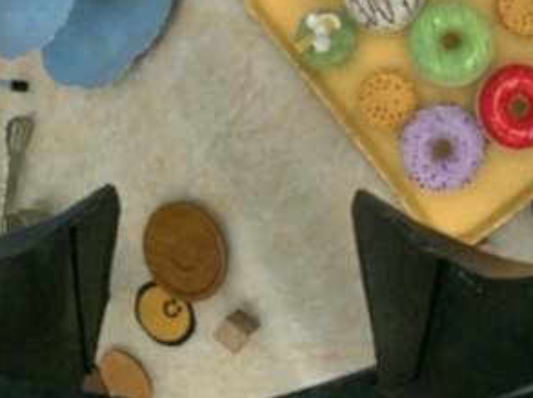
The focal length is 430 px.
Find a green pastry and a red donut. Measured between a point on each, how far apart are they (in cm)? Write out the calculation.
Green pastry: pixel (319, 35), depth ≈ 32.6 cm
Red donut: pixel (515, 84), depth ≈ 27.2 cm
Offset in the image plane ≈ 14.6 cm
Depth offset = 32.6 - 27.2 = 5.4 cm
Straight-line distance = sqrt(offset in the image plane^2 + depth offset^2) = sqrt(14.6^2 + 5.4^2) = 15.6 cm
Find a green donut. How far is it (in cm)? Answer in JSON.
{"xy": [464, 53], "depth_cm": 28.8}
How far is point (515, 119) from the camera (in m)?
0.275
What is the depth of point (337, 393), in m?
0.365
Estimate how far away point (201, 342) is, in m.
0.433
